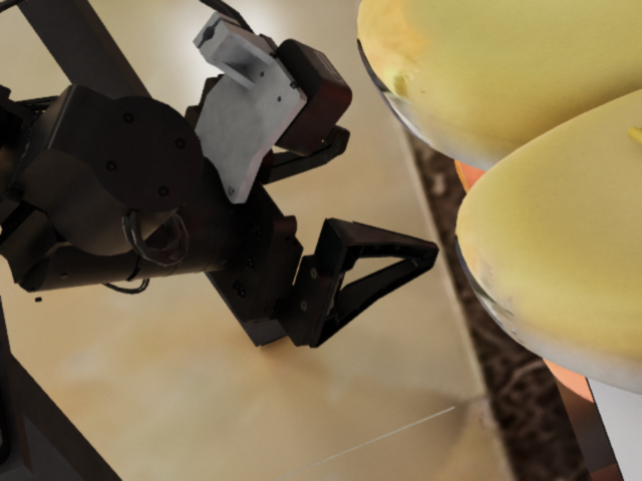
Prompt: Which lies at the greater depth: point <301, 71> or point <102, 52>? Return JSON.
Response: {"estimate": "point <102, 52>"}

Prompt: I wonder if point <223, 242> is further away from the camera than point <447, 125>. Return JSON.
Response: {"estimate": true}

Prompt: How far does the camera sit from point <430, 95>? Use centimetres. Return JSON.
Response: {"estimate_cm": 80.1}

Prompt: How far is point <147, 249> from me, looking through this camera? Use centimetres. Return JSON.
Response: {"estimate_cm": 107.5}

